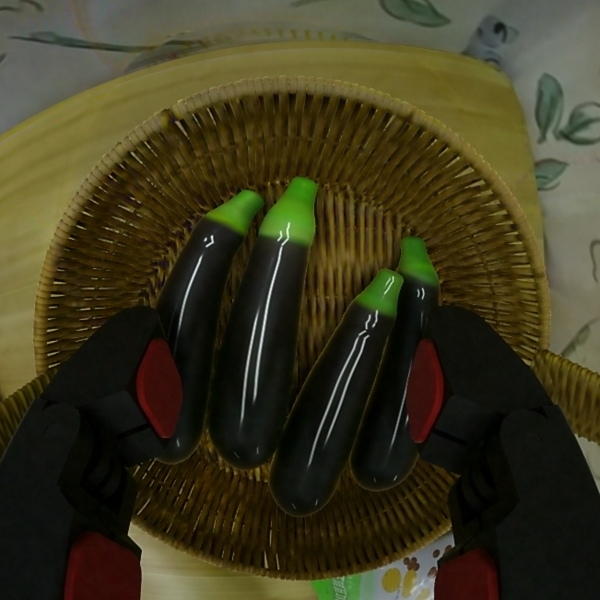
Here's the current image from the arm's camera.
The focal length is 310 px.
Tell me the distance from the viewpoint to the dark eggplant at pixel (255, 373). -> 142 millimeters.
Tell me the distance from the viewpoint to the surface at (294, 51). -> 166 millimeters.
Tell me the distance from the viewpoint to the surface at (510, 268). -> 133 millimeters.
